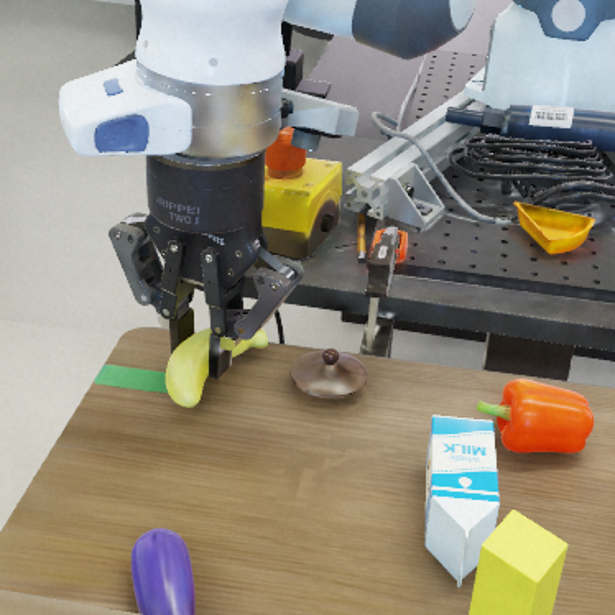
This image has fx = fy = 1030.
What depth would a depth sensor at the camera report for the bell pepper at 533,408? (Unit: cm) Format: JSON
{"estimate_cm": 66}
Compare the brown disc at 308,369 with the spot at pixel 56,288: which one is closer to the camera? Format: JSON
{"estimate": "brown disc at 308,369"}
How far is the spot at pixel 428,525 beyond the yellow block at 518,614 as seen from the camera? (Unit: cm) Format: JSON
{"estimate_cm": 13}
